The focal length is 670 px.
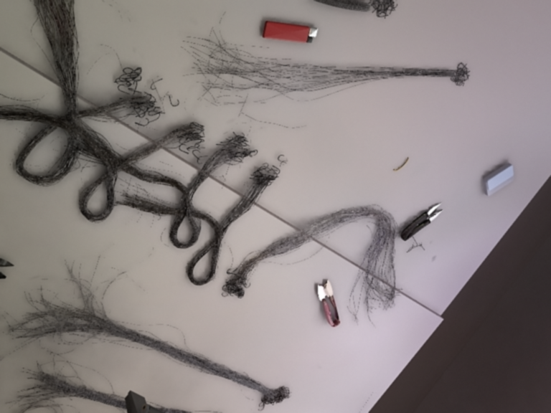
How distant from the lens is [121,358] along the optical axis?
0.98 m

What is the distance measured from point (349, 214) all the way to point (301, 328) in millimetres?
216

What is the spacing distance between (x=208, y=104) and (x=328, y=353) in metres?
0.55

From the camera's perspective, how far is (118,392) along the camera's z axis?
100.6 cm

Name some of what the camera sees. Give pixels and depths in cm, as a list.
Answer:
- pale elongated block [484, 181]: 118.7 cm

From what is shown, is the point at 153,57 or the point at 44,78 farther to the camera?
the point at 153,57

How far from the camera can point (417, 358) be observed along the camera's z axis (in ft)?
8.66

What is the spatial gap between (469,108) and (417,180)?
142 millimetres

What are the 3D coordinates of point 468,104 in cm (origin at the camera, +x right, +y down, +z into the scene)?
(31.3, -16.5, 108.7)

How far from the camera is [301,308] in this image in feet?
3.64

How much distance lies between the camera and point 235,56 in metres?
0.85

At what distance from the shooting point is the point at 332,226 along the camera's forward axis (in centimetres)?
107.1

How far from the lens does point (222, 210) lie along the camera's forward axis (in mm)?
939

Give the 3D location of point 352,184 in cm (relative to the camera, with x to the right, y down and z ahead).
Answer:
(12.0, -3.4, 104.9)

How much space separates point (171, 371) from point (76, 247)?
0.936ft

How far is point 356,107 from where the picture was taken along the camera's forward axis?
98.2cm

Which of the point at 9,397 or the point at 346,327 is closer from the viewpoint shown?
the point at 9,397

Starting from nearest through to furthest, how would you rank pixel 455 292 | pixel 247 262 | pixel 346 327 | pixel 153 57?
pixel 153 57 < pixel 247 262 < pixel 346 327 < pixel 455 292
